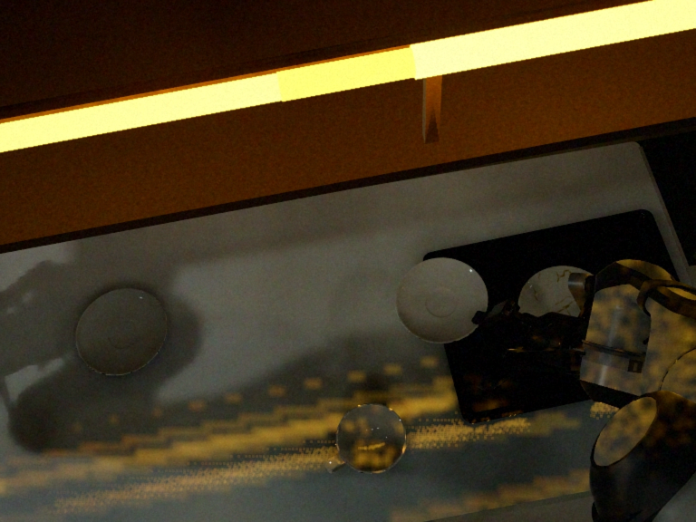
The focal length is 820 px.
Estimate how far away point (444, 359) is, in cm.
134.0
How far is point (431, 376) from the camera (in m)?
1.329
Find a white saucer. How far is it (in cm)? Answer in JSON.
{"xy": [438, 316], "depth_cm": 130.9}
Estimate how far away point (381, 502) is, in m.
1.249
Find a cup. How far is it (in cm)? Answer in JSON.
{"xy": [382, 437], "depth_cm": 128.3}
